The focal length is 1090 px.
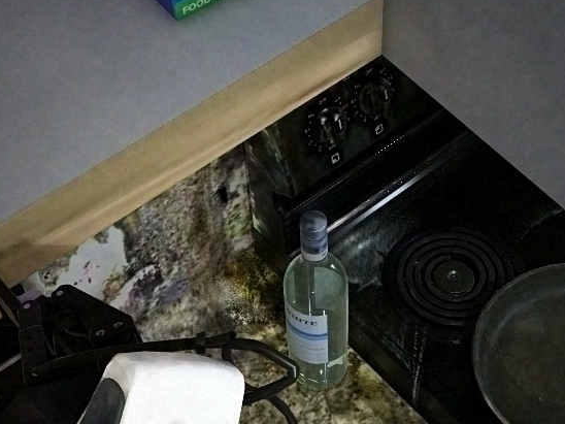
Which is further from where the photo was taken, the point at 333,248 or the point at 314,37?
the point at 333,248

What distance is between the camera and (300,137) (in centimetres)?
128.9

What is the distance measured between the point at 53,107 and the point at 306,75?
7.96 inches

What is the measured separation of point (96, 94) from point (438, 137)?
0.79 m

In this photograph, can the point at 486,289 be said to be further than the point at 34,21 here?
Yes

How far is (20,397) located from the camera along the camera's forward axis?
51.1 cm

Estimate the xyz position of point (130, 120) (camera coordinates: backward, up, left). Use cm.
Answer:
(-80.3, 6.7, 11.1)

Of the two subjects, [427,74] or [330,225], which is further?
[330,225]

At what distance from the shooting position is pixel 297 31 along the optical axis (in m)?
0.85

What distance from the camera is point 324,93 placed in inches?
50.46

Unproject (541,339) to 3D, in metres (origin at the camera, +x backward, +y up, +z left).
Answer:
(-1.350, -0.158, -0.321)

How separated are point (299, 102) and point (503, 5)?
0.667ft

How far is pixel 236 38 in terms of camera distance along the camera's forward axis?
85.1 cm

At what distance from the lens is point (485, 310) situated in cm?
133.3

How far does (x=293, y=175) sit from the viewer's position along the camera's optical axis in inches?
51.54

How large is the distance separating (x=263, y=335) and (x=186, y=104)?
684 mm

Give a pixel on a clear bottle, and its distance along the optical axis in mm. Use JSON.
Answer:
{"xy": [306, 318], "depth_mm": 1261}

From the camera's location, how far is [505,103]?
31.97 inches
